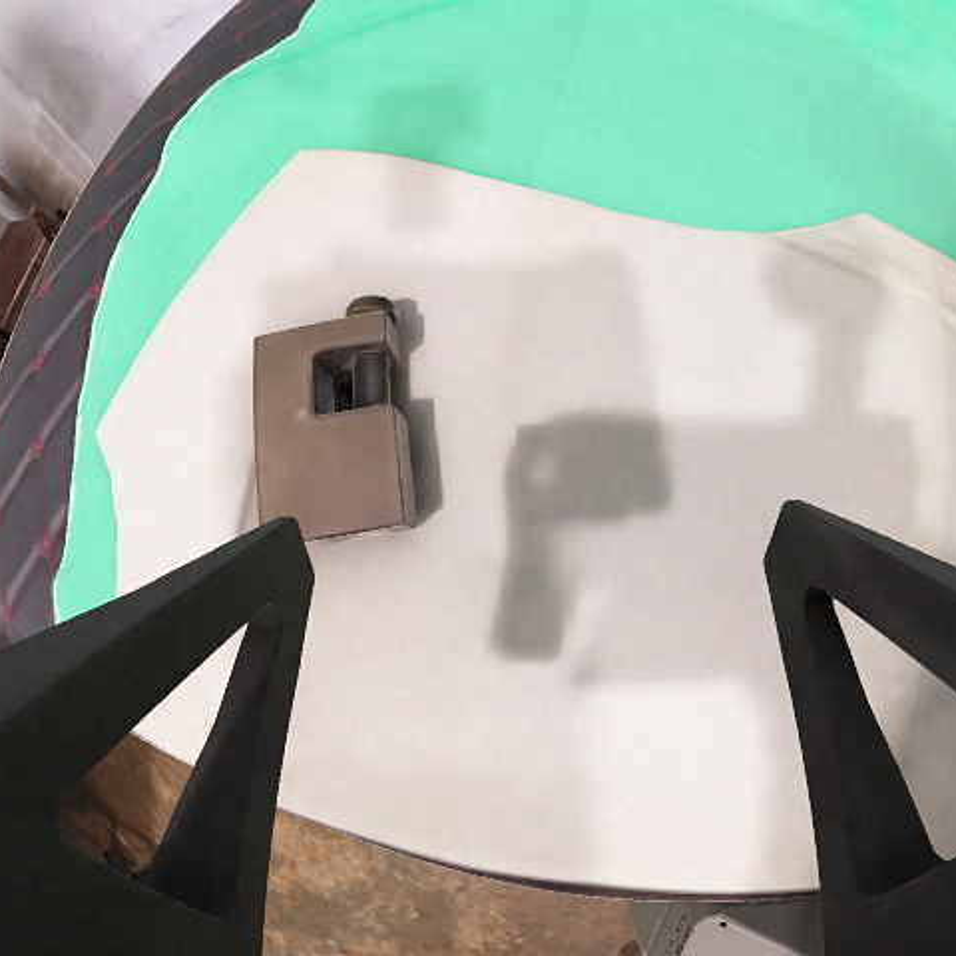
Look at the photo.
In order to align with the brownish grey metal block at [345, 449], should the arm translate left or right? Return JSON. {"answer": "left"}
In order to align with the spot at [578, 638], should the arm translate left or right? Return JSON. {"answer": "right"}
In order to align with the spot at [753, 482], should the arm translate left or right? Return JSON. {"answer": "right"}
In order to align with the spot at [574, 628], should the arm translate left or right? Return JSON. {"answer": "right"}
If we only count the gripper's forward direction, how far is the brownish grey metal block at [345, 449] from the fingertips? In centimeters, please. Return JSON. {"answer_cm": 6.1}
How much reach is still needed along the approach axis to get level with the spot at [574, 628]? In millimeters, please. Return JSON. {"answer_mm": 39}
